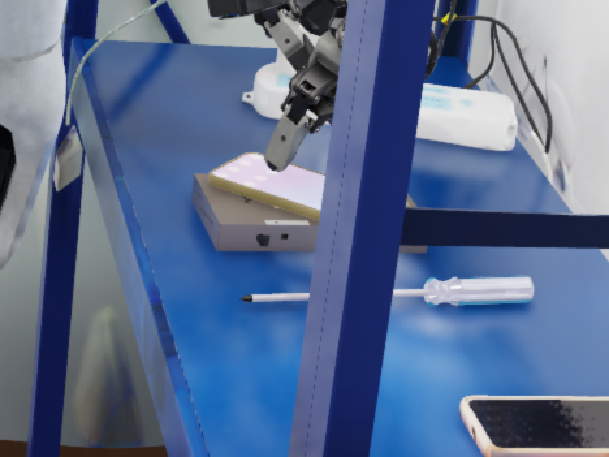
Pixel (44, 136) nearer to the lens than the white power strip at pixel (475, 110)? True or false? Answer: True.
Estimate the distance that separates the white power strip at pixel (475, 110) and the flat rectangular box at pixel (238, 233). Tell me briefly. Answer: Around 0.38 meters.
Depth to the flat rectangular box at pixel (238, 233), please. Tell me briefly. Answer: Close to 2.00 meters.
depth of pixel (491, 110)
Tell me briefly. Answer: That's 2.31 meters.
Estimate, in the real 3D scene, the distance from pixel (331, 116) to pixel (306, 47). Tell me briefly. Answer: Around 0.15 meters, point to point.
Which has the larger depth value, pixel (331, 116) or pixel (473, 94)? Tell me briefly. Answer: Pixel (473, 94) is more distant.
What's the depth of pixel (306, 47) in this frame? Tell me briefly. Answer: Roughly 2.12 meters from the viewpoint.
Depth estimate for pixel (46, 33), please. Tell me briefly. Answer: Approximately 1.90 meters.
